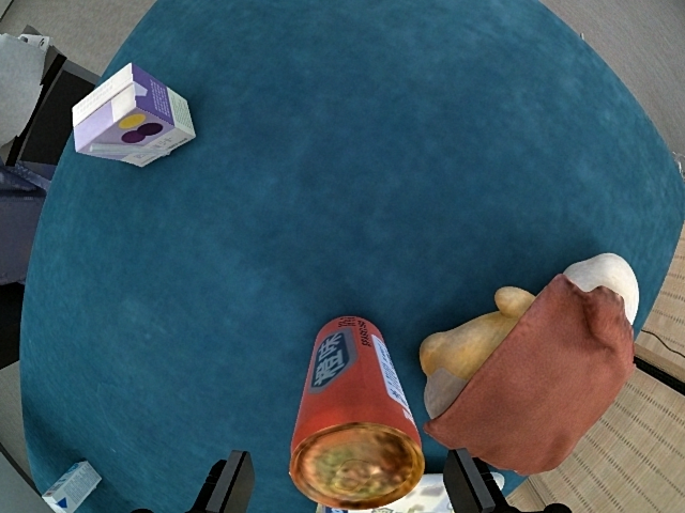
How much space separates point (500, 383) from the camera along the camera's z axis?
0.513 feet

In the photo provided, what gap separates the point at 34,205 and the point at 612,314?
0.770m

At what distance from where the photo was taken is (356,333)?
0.194 meters

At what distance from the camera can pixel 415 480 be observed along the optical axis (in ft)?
0.326

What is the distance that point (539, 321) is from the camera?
0.157 meters

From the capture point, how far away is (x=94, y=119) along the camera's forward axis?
0.468 feet

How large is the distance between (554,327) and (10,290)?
2.969 ft

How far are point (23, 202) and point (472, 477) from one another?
0.659m

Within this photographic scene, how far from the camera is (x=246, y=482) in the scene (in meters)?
0.096

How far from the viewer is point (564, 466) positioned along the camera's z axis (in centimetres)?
53.5

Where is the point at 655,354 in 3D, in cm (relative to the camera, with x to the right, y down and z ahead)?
(85.0, 26.6, 47.2)

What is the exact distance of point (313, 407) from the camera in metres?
0.116

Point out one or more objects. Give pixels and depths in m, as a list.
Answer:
- purple carton (107, 114): 0.143 m
- red drink can (366, 412): 0.104 m
- reddish brown cloth (517, 422): 0.154 m

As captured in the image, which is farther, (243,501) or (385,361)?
(385,361)

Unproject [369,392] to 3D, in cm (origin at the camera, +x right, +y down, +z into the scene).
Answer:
(1.1, 5.7, 11.8)

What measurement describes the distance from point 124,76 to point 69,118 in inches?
11.86

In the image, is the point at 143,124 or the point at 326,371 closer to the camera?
the point at 326,371

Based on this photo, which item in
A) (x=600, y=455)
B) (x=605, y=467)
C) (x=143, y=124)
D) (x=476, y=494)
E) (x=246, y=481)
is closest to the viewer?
(x=476, y=494)
